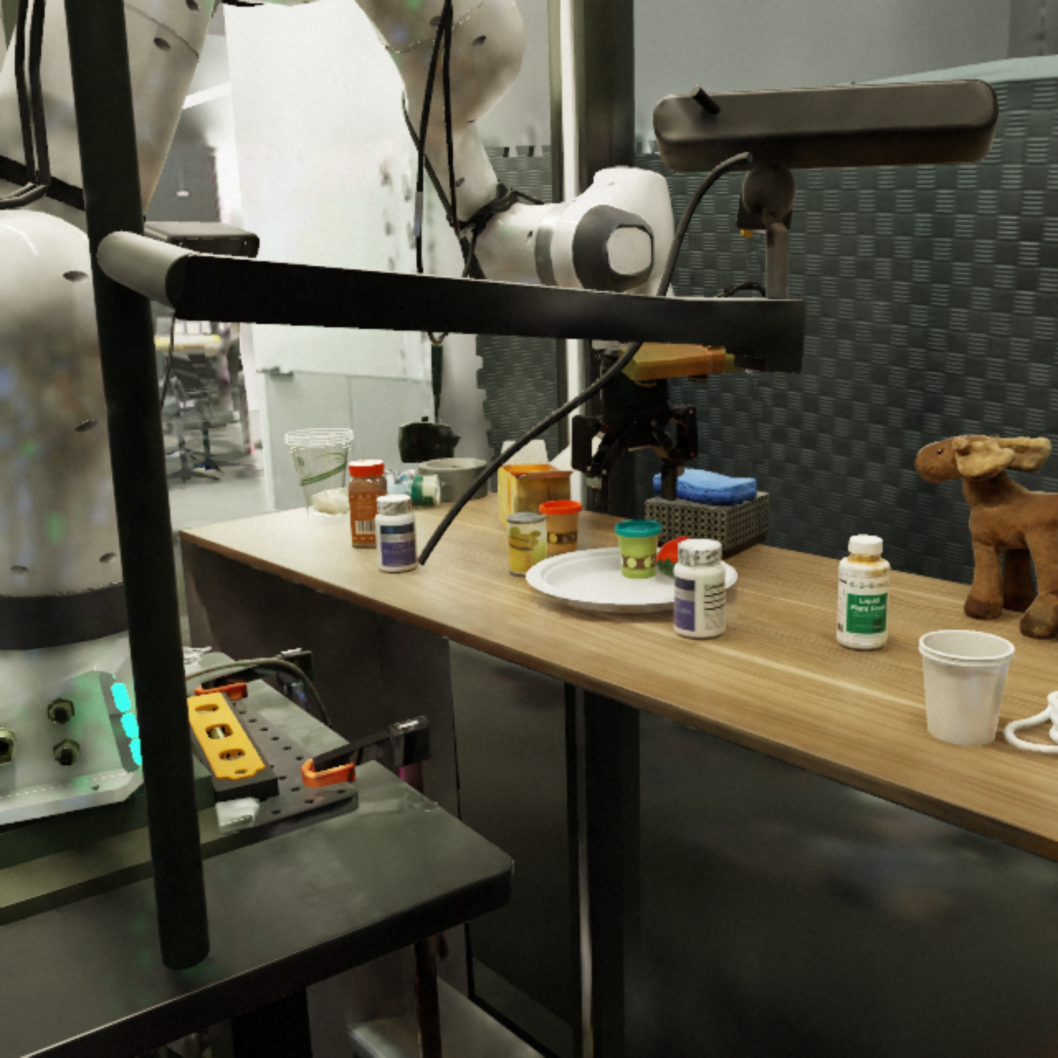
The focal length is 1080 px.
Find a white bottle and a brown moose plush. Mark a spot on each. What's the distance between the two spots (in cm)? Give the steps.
White bottle: pixel (870, 617), depth ≈ 91.8 cm
Brown moose plush: pixel (996, 509), depth ≈ 98.4 cm
Offset in the image plane ≈ 16.3 cm
Depth offset = 98.4 − 91.8 = 6.6 cm
Distance = √(offset in the image plane² + depth offset²) = √(16.3² + 6.6²) = 17.6 cm
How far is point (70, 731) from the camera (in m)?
0.738
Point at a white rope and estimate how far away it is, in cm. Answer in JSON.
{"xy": [1037, 718], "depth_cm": 76.8}
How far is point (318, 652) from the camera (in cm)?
156.9
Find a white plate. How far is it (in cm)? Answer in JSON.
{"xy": [577, 577], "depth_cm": 118.2}
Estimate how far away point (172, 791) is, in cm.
58.5
